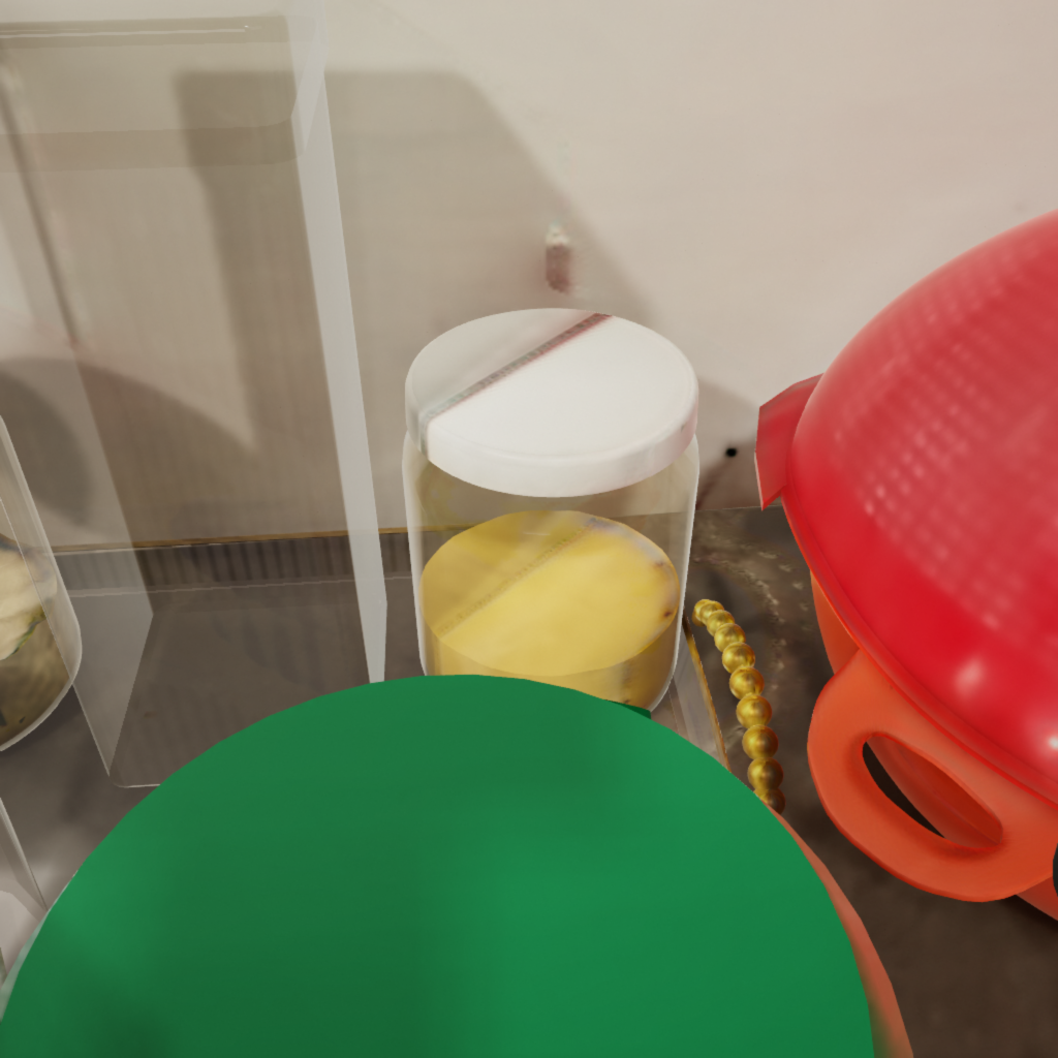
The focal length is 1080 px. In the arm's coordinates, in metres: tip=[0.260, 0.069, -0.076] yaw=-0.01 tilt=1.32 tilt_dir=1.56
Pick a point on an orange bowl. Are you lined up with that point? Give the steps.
Orange bowl: at (993, 865)
Going straight down, the gripper lands at: (469, 958)
Gap right in the image ≈ 0.112 m
Gap up in the image ≈ 0.095 m
Image right, in the arm's axes = (cos(yaw), sin(yaw)) = (cos(-0.01), sin(-0.01)) = (1.000, -0.010)
Image up, in the arm's axes = (-sin(yaw), cos(yaw)) = (0.010, 1.000)
Move = gap right · image right + gap up · image up = 0.112 · (1.000, -0.010) + 0.095 · (0.010, 1.000) = (0.113, 0.094) m
Target = tip + move = (0.260, 0.069) + (0.113, 0.094) = (0.373, 0.163) m
Distance to move = √(0.113² + 0.094²) = 0.147 m
Lined up (within 0.02 m)? 0.147 ≥ 0.02, so no
